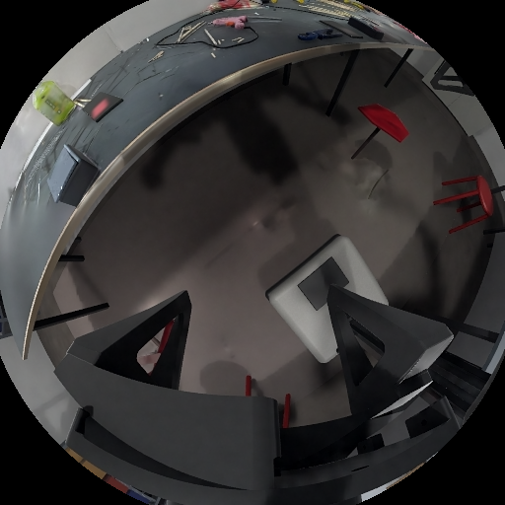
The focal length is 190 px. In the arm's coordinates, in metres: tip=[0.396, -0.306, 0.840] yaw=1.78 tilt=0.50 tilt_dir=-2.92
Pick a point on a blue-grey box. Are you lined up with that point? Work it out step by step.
Blue-grey box: at (78, 177)
Where the gripper would land: (259, 263)
Offset right in the picture ≈ -0.315 m
Offset up in the picture ≈ 0.181 m
Picture right, in the arm's axes = (cos(yaw), sin(yaw)) = (cos(1.78), sin(1.78)) = (-0.208, 0.978)
Picture up, in the arm's axes = (-sin(yaw), cos(yaw)) = (-0.978, -0.208)
Move = offset right × picture right + offset up × picture up = -0.315 × (-0.208, 0.978) + 0.181 × (-0.978, -0.208) = (-0.111, -0.346) m
New position = tip + move = (0.396, -0.306) + (-0.111, -0.346) = (0.285, -0.652) m
Distance to move = √((-0.111)² + (-0.346)²) = 0.363 m
Lined up (within 0.02 m)? 0.363 ≥ 0.02, so no
